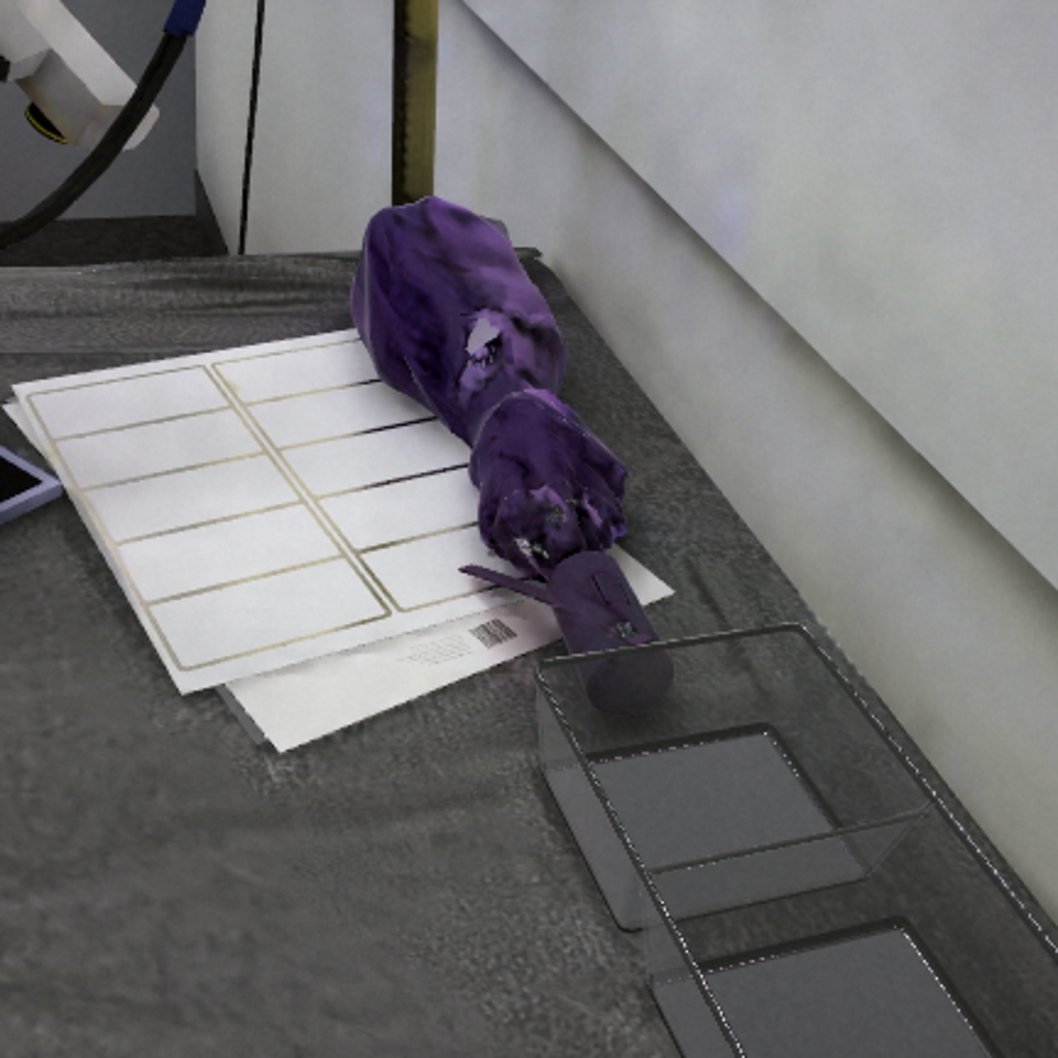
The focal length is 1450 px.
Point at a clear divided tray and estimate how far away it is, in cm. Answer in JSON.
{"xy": [782, 804], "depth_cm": 59.6}
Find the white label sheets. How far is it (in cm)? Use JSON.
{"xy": [304, 493], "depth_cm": 74.5}
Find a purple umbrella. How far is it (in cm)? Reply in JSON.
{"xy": [442, 319], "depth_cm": 81.0}
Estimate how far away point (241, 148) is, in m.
2.208
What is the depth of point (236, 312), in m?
0.912
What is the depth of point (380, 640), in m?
0.658
